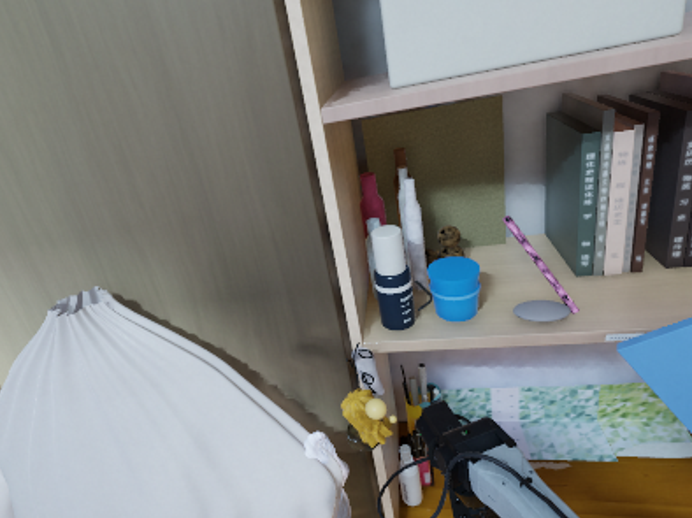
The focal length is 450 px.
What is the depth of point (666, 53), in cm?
43.7
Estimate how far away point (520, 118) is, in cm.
76.3
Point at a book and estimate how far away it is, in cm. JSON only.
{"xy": [627, 141], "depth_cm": 59.7}
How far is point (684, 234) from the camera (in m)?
0.640
